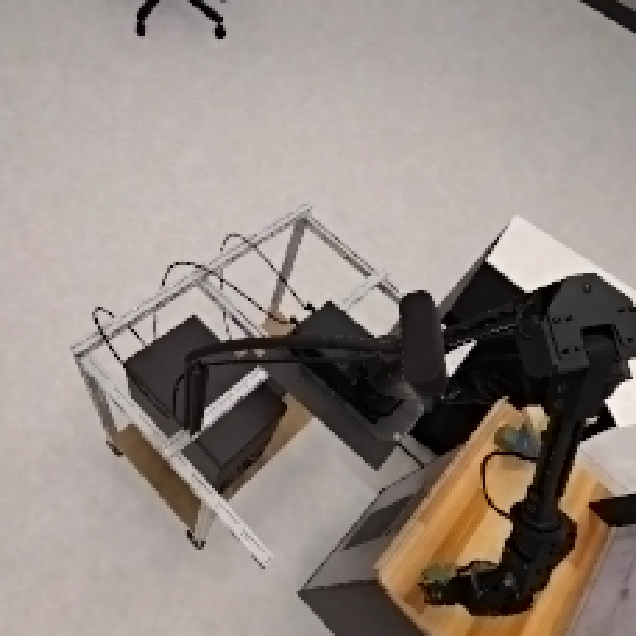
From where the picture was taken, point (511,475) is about 29.2 in away.
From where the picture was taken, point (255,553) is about 22.6 in away.
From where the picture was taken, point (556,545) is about 16.9 in away.
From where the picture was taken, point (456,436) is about 48.1 in away.
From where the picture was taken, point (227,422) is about 28.6 in away.
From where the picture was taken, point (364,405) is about 26.3 in away.
